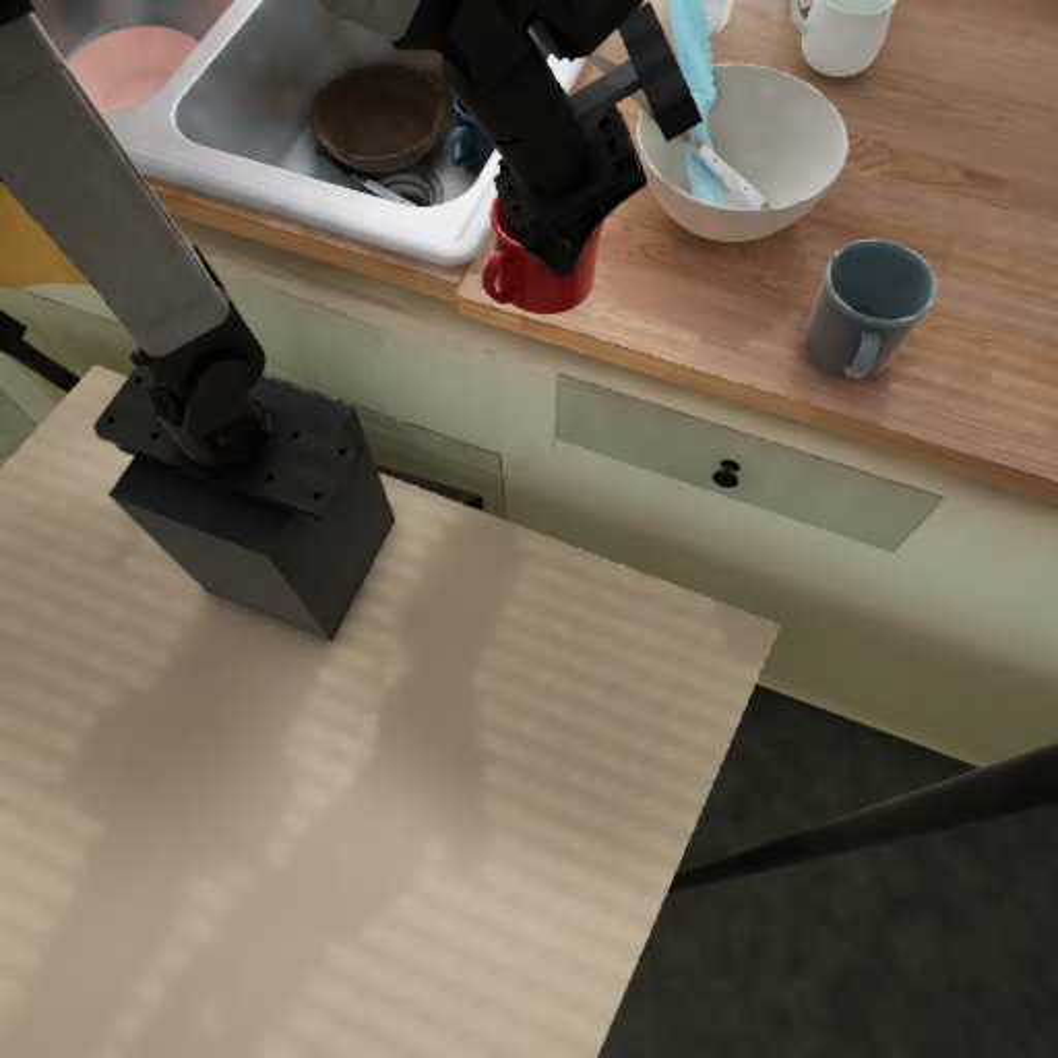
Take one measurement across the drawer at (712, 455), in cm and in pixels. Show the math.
Real span: about 39.9 cm
Opposite edges: (558, 404), (917, 523)
Span in the image = sqrt((917 - 558)^2 + (523 - 404)^2) = 378 px
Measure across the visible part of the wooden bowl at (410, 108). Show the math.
Real span: about 18.3 cm
Opposite edges: (309, 117), (445, 117)
Span in the image = 445 - 309 = 136 px
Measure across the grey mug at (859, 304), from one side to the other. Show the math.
Real span: about 8.8 cm
Opposite edges: (822, 280), (909, 337)
Span in the image = sqrt((909 - 822)^2 + (337 - 280)^2) = 104 px
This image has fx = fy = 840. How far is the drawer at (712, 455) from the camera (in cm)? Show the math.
Distance = focal length * real span / span in the image = 840 * 39.9 / 378 = 88.7 cm
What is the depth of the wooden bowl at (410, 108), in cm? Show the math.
Distance = focal length * real span / span in the image = 840 * 18.3 / 136 = 113.0 cm
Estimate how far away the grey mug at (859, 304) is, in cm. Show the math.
Distance = focal length * real span / span in the image = 840 * 8.8 / 104 = 71.1 cm
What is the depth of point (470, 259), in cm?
81.7
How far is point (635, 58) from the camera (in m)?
0.54
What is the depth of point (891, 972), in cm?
136.6
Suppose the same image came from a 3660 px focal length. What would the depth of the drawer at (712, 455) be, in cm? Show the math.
Distance = focal length * real span / span in the image = 3660 * 39.9 / 378 = 386.3 cm
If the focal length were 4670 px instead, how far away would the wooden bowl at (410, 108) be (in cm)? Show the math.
Distance = focal length * real span / span in the image = 4670 * 18.3 / 136 = 628.4 cm
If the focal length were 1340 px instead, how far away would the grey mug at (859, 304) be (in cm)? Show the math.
Distance = focal length * real span / span in the image = 1340 * 8.8 / 104 = 113.4 cm
